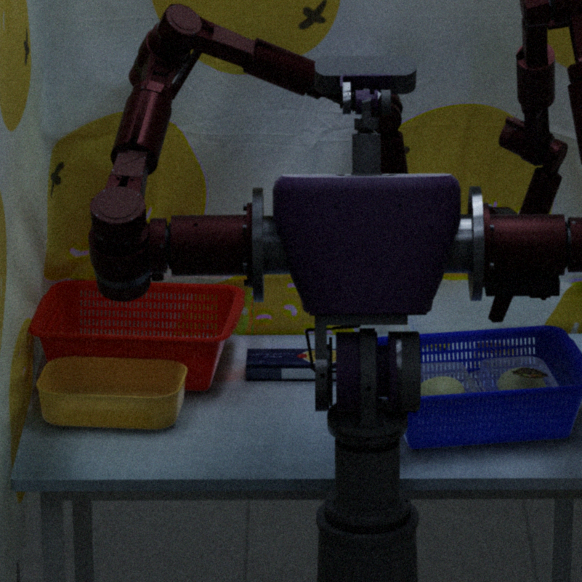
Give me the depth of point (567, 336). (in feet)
15.3ft
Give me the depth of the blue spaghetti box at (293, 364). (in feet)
15.6ft
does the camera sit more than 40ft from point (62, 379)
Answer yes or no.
no
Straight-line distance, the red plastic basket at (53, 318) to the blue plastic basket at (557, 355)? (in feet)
2.9ft
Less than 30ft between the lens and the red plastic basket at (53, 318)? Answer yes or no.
yes
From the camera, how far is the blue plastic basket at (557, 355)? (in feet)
15.3ft
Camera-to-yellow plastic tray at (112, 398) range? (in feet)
15.0ft
